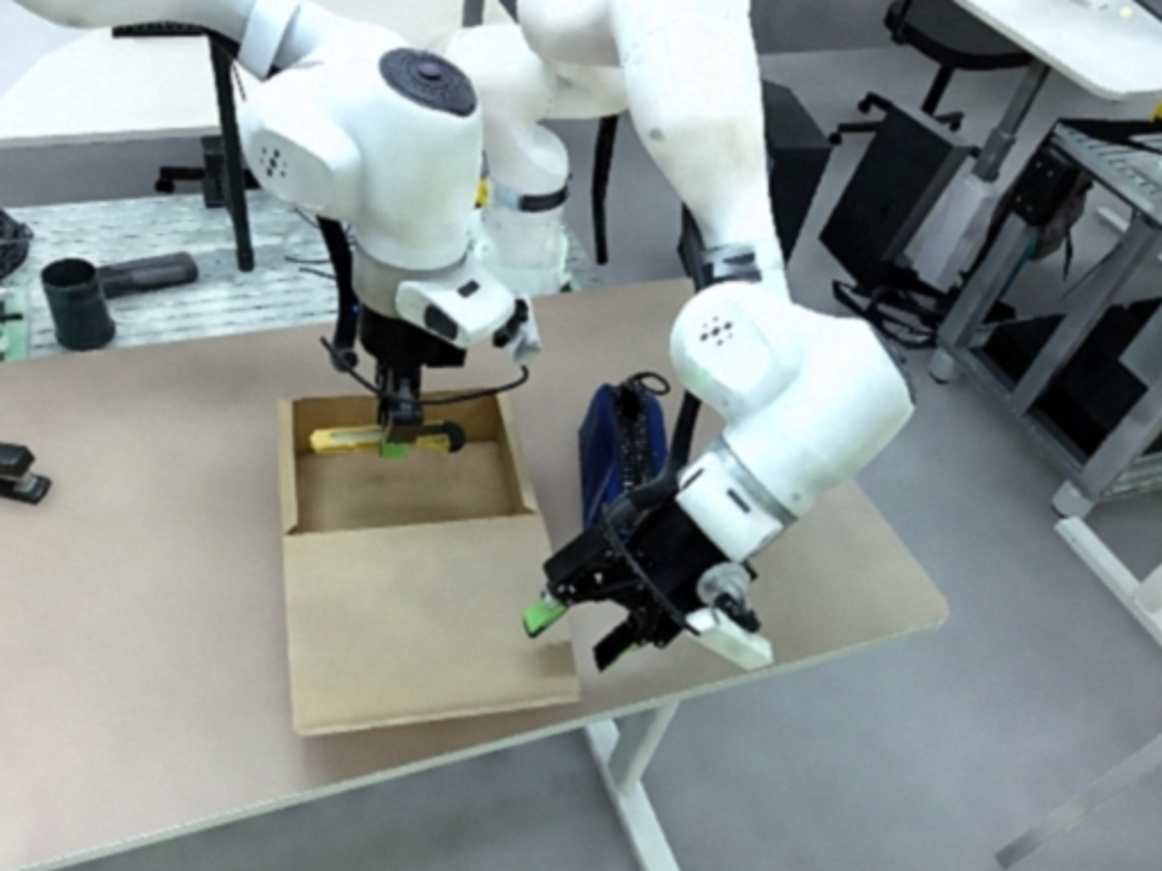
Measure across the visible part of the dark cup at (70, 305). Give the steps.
Actual size ≈ 7.6 cm
Endpoints: (50, 313), (104, 294)
Apparent size = √((104 − 50)² + (313 − 294)²) = 57 px
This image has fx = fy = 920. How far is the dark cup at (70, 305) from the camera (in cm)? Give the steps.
Distance from the camera = focal length × actual size / apparent size = 920 × 7.6 / 57 = 122.7 cm
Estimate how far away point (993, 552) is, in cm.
221.4
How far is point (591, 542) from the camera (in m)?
0.707
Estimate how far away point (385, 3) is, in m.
2.098
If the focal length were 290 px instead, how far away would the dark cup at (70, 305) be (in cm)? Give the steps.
Distance from the camera = focal length × actual size / apparent size = 290 × 7.6 / 57 = 38.7 cm
